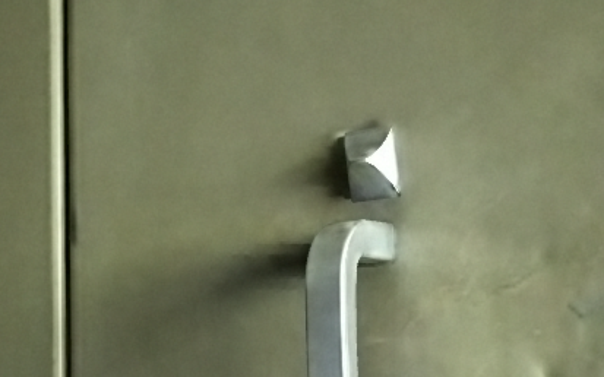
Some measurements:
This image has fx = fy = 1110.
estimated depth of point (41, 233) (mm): 310
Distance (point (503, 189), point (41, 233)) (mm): 132
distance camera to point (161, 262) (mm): 292
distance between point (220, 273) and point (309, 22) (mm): 67
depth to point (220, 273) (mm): 283
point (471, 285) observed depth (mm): 252
